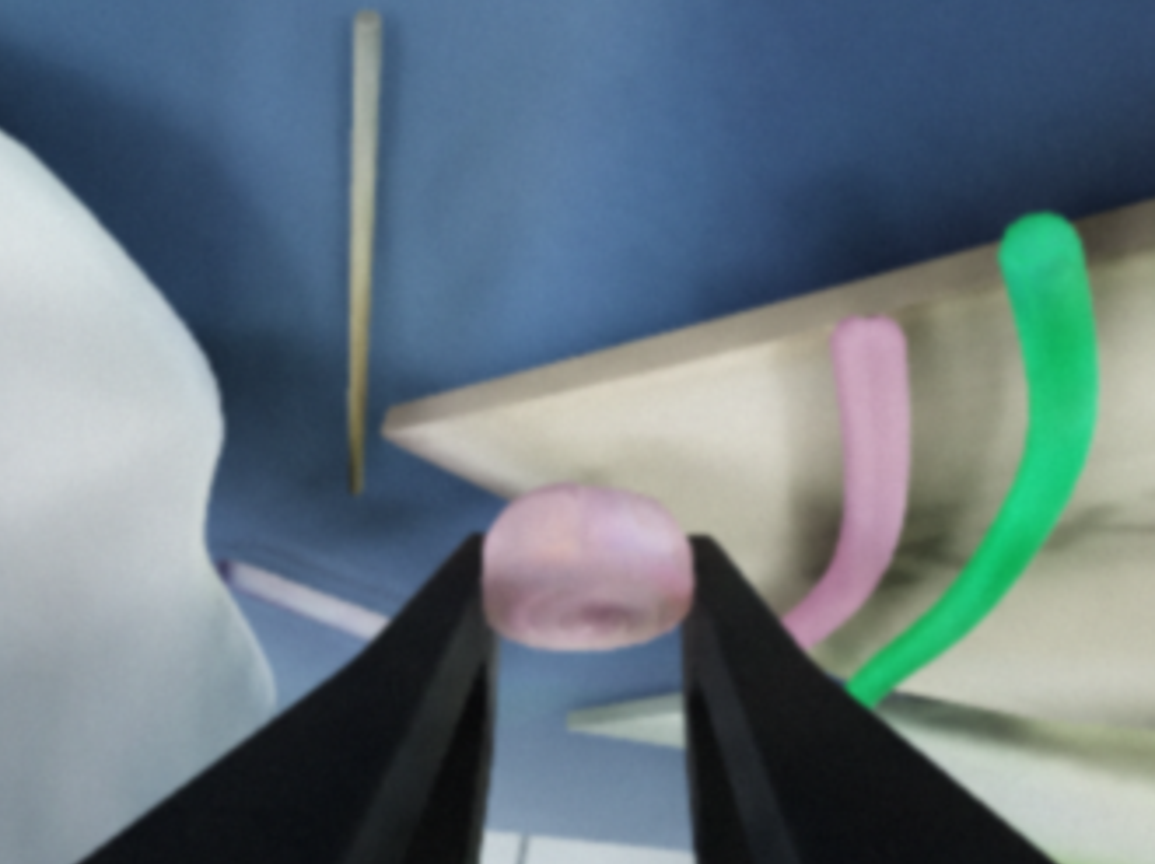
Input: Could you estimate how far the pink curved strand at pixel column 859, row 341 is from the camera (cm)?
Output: 8.8 centimeters
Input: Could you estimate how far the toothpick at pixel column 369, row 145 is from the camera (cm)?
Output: 9.2 centimeters
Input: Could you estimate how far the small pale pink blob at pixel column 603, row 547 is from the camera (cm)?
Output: 9.8 centimeters
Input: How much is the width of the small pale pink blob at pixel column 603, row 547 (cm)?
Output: 2.1 centimeters
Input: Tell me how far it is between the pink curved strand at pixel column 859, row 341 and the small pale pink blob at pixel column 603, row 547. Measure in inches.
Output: 1.2 inches
